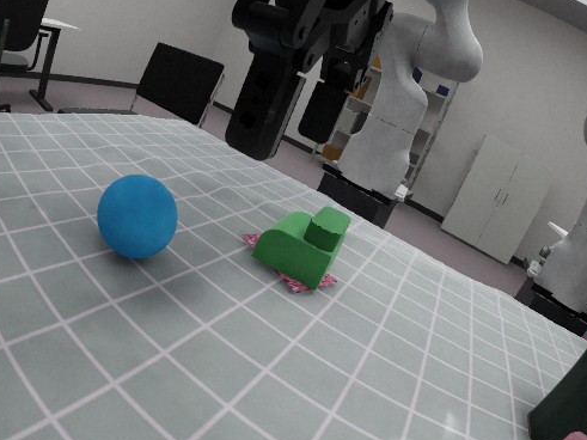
Measured across, the green toy block comes to 2 inches.
Seen from the camera, of the green toy block and the blue ball the further one is the green toy block.
The chair at (170, 86) sits 55 inches from the camera.
